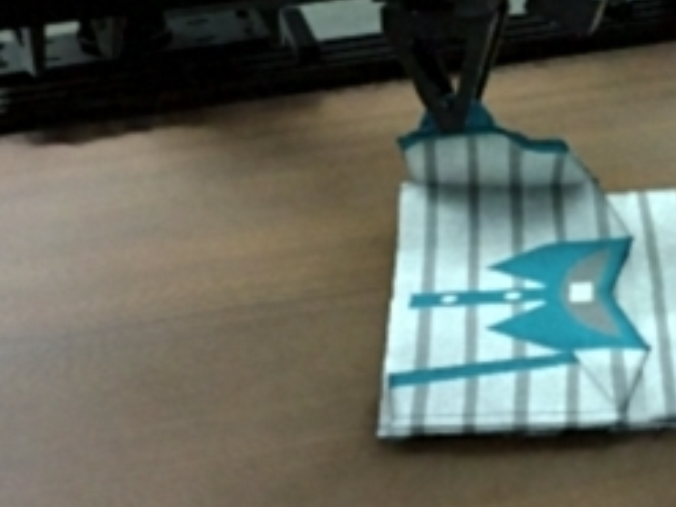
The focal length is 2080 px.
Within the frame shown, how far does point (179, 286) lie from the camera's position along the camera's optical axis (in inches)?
48.86

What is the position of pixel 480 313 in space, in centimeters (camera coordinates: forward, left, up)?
(115.4, -7.9, -3.3)

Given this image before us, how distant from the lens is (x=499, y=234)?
1.243 meters

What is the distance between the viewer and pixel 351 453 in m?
1.046

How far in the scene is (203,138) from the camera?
4.775 feet

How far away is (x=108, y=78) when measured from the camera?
1530 millimetres

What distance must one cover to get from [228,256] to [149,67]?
1.037 feet

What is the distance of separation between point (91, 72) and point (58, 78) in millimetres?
23

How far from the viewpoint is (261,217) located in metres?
1.323

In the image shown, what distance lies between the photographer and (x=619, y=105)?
145.1cm

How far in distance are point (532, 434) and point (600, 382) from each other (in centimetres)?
5.3

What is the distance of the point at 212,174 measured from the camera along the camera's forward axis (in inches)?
54.93

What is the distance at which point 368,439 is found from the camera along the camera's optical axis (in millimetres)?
1057

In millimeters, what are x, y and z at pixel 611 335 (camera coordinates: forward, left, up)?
(1115, -148, -44)

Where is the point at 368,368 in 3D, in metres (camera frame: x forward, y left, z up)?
(1.127, -0.016, -0.062)
